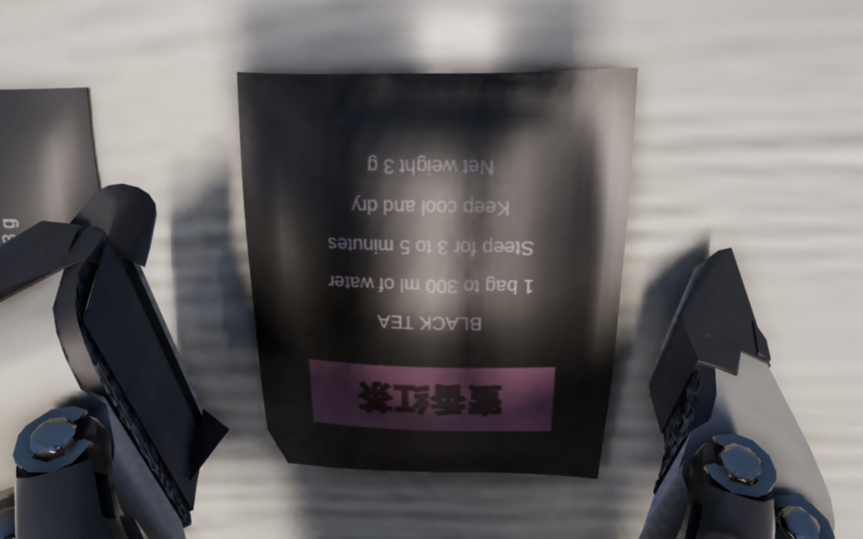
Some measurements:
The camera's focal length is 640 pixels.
Edge to edge, the pink label black packet located at 428,269 spans 8 cm.
The depth of the pink label black packet located at 428,269 is 13 cm.
